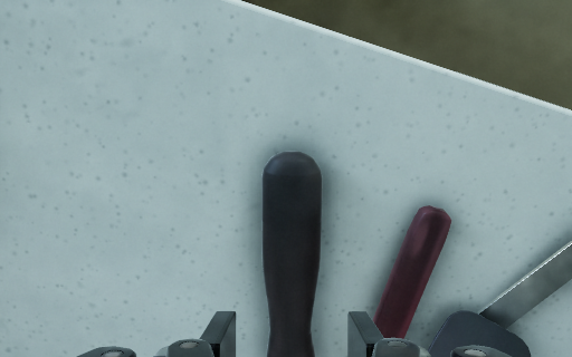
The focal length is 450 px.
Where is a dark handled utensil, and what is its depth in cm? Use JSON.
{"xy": [288, 195], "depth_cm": 20.7}
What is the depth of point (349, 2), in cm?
36.7
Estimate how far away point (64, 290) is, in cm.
25.0
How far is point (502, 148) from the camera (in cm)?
21.8
